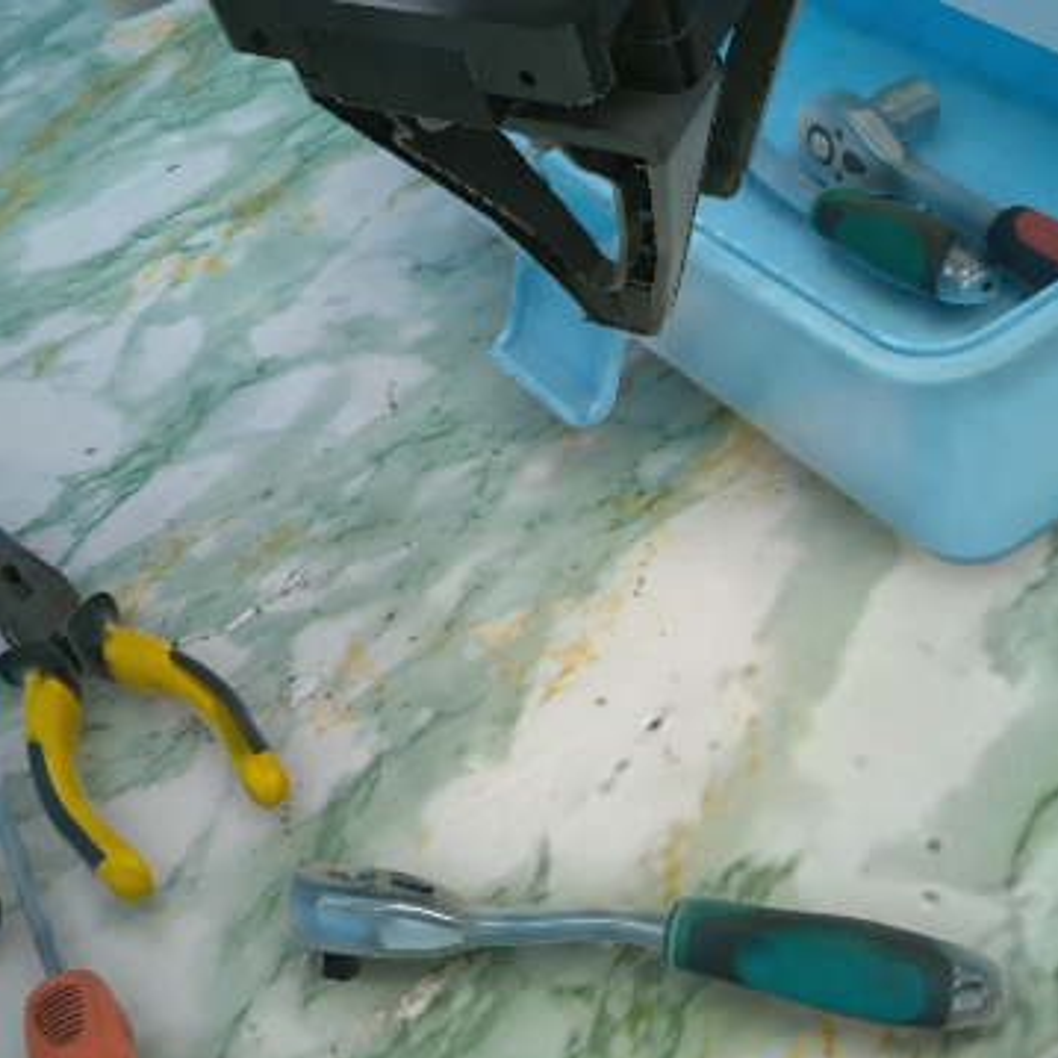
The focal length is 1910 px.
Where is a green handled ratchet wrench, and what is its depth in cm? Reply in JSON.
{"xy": [708, 935], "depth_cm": 37.9}
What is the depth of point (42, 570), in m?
0.53
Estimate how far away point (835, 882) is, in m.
0.41
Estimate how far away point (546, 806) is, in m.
0.44
